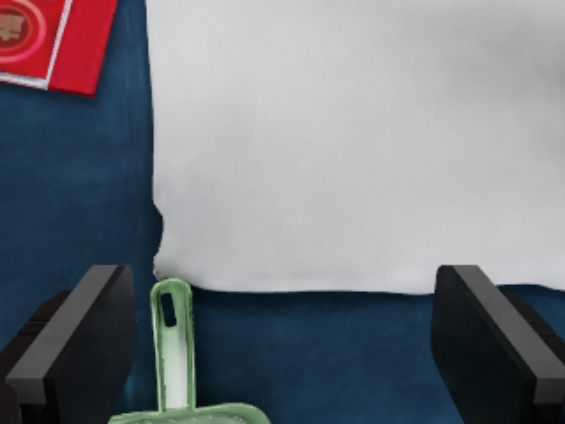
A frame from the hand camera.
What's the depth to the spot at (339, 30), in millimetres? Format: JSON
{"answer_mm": 386}

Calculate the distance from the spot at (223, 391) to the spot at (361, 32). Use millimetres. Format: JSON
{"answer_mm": 273}

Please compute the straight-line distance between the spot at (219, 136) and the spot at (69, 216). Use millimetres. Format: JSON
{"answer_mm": 108}

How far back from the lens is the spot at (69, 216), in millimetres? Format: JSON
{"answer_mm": 326}

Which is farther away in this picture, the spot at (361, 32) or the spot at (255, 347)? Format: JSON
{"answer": "spot at (361, 32)"}

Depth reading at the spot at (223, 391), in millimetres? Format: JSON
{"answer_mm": 323}

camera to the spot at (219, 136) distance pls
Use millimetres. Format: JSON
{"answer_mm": 343}

